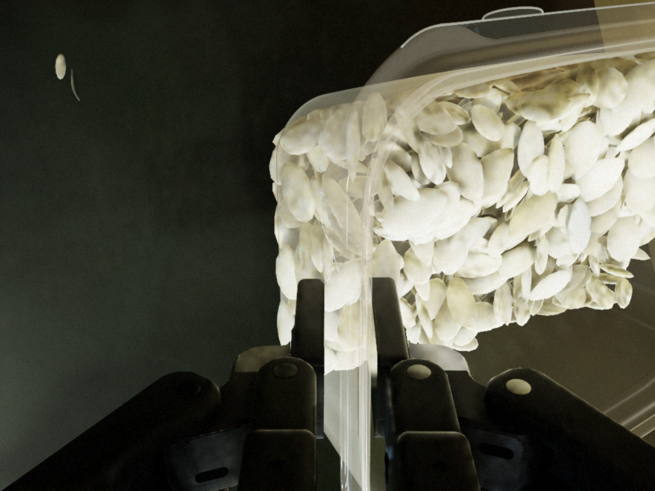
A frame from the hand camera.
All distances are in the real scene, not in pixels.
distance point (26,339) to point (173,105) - 87 millimeters
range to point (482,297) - 253 millimeters
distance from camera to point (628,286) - 248 millimeters
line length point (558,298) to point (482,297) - 37 millimeters
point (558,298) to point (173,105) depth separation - 48 millimeters
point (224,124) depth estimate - 236 millimeters
